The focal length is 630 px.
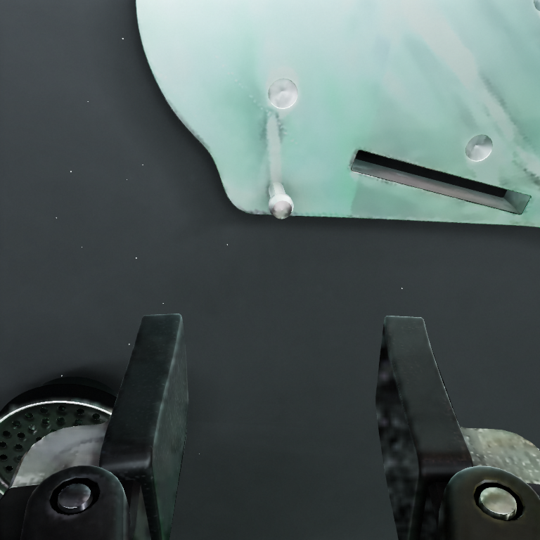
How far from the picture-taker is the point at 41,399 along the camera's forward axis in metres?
0.332

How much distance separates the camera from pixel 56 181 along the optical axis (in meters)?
0.311

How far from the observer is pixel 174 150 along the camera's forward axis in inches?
12.20

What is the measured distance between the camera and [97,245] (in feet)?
1.084

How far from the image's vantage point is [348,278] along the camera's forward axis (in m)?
0.357

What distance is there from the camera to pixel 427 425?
0.290 ft

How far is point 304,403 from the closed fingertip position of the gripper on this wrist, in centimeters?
28.8

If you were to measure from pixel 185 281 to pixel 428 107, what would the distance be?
0.156 metres

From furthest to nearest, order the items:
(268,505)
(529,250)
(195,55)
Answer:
(268,505) → (529,250) → (195,55)

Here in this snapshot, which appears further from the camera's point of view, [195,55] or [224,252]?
[224,252]

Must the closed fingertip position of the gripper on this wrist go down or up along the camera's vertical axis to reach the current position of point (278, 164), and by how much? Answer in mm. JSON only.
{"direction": "up", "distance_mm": 66}

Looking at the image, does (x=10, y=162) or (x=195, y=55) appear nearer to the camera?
(x=195, y=55)

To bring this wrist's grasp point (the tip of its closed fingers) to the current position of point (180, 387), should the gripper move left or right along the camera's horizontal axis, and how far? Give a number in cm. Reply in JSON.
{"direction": "left", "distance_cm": 1.8}

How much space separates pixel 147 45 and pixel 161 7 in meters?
0.016

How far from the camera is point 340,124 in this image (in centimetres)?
28.9

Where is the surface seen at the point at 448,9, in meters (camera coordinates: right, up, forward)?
(0.077, 0.111, 0.269)

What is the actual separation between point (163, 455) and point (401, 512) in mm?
37

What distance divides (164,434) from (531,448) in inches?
2.07

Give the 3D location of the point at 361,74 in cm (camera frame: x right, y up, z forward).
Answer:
(4.1, 8.7, 27.8)

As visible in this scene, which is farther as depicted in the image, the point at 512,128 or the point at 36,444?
the point at 512,128

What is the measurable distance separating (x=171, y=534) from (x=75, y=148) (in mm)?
285

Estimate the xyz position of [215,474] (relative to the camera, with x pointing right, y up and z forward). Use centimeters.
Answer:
(-3.7, -13.7, 42.1)

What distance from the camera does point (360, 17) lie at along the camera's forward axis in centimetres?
26.7

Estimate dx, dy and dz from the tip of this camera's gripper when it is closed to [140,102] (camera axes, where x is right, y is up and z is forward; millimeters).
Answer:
(-63, 95, 177)

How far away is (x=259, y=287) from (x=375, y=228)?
2.85 inches

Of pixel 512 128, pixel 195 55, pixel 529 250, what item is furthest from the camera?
pixel 529 250

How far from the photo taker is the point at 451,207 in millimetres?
316
